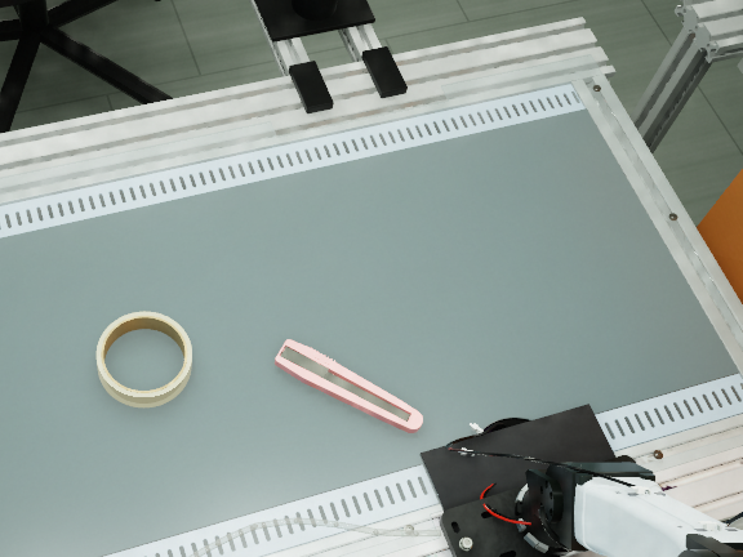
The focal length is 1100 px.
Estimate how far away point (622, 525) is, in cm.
79.6
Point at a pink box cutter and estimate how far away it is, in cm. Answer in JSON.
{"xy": [306, 359], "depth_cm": 106.4}
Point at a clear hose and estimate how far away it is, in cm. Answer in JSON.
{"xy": [232, 534], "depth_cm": 96.7}
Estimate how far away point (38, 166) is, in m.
1.172
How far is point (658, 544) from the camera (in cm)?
73.7
